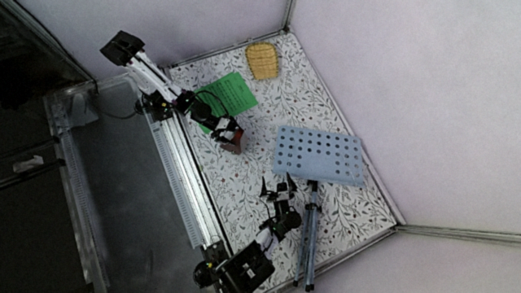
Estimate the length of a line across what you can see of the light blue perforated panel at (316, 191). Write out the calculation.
True size ≈ 67.0 cm
Edge pixels: (303, 288), (325, 131)
Size in the image = √((325 − 303)² + (288 − 131)²) = 159 px
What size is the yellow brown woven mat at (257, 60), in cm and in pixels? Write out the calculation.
True size ≈ 16.0 cm
Edge pixels: (247, 62), (278, 58)
Size in the image = √((278 − 247)² + (62 − 58)²) = 31 px
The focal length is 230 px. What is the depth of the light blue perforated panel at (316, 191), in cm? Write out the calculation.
Depth = focal length × true size / size in the image = 230 × 67.0 / 159 = 96.9 cm
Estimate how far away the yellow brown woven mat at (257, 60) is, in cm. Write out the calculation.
Depth = focal length × true size / size in the image = 230 × 16.0 / 31 = 118.7 cm
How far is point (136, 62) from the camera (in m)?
0.699
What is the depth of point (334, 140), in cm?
108.5
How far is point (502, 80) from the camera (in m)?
0.529
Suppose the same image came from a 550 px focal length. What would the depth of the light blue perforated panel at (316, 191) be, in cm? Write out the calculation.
Depth = focal length × true size / size in the image = 550 × 67.0 / 159 = 231.8 cm
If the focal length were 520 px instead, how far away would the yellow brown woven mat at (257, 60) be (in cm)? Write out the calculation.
Depth = focal length × true size / size in the image = 520 × 16.0 / 31 = 268.4 cm
